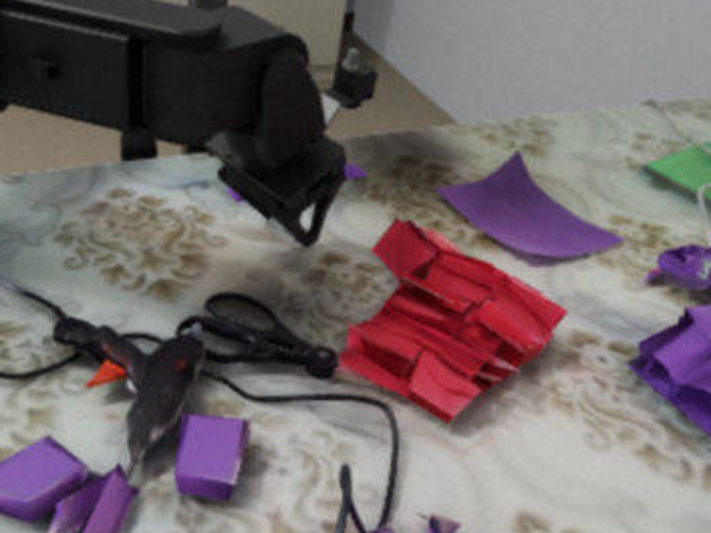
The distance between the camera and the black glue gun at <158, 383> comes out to 0.55 meters.
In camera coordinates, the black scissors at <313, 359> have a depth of 0.61 meters.
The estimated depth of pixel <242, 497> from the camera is 0.52 meters.
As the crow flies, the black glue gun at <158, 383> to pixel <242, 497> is 0.10 meters.
